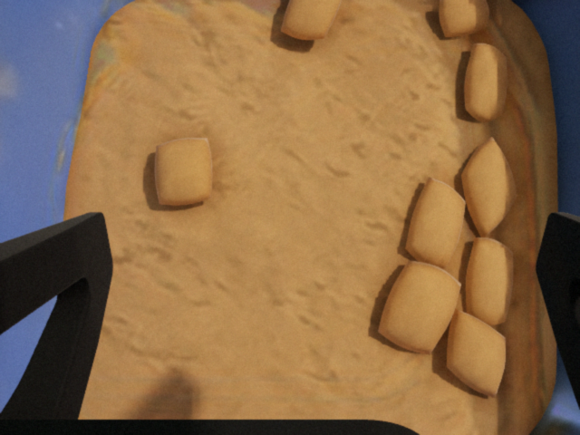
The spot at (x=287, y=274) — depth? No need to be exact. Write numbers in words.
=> twenty-six centimetres
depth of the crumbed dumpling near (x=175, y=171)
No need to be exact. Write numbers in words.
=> twenty-six centimetres
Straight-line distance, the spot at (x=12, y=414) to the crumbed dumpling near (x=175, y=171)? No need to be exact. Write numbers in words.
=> sixteen centimetres
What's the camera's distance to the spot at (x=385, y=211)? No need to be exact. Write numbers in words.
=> twenty-seven centimetres
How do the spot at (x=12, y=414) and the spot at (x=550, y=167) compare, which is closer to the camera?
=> the spot at (x=12, y=414)
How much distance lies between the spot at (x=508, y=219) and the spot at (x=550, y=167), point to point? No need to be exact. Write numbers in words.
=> three centimetres
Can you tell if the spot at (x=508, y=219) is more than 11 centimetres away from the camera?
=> yes
